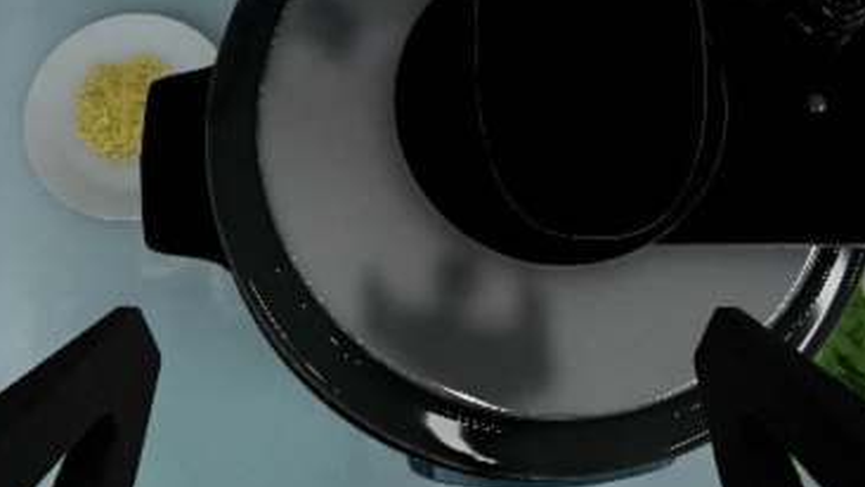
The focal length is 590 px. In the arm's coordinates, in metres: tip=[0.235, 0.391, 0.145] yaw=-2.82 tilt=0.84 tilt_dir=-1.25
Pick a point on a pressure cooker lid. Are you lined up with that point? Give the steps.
Pressure cooker lid: pixel (428, 206)
Spot straight below the gripper: (424, 312)
Error right in the image ≈ 0.001 m
Error up in the image ≈ 0.032 m
Image right, in the arm's axes = (cos(yaw), sin(yaw)) = (cos(-2.82), sin(-2.82)) = (-0.949, -0.316)
Image up, in the arm's axes = (-sin(yaw), cos(yaw)) = (0.316, -0.949)
Move = error right × image right + error up × image up = 0.001 × (-0.949, -0.316) + 0.032 × (0.316, -0.949) = (0.009, -0.031) m
Goal = tip + move = (0.235, 0.391) + (0.009, -0.031) = (0.244, 0.360) m
Length of the move = √(0.009² + (-0.031)²) = 0.032 m
Lined up (within 0.02 m)? 0.032 ≥ 0.02, so no
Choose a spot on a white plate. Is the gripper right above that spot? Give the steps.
White plate: pixel (145, 36)
Spot straight below the gripper: (424, 312)
Error right in the image ≈ -0.207 m
Error up in the image ≈ 0.193 m
Image right, in the arm's axes = (cos(yaw), sin(yaw)) = (cos(-2.82), sin(-2.82)) = (-0.949, -0.316)
Image up, in the arm's axes = (-sin(yaw), cos(yaw)) = (0.316, -0.949)
Move = error right × image right + error up × image up = -0.207 × (-0.949, -0.316) + 0.193 × (0.316, -0.949) = (0.257, -0.118) m
Goal = tip + move = (0.235, 0.391) + (0.257, -0.118) = (0.492, 0.273) m
Length of the move = √(0.257² + (-0.118)²) = 0.283 m
Lined up (within 0.02 m)? 0.283 ≥ 0.02, so no
